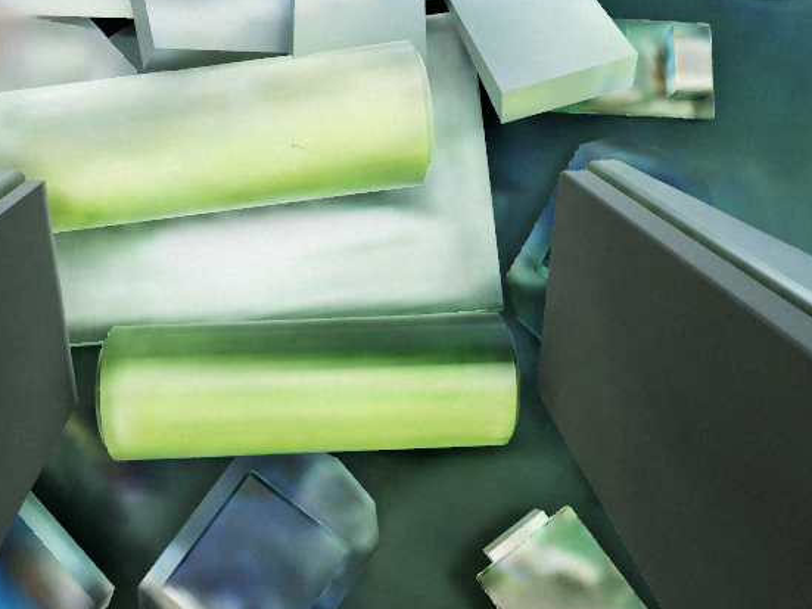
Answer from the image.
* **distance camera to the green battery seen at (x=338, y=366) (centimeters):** 9
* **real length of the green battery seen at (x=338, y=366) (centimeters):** 5
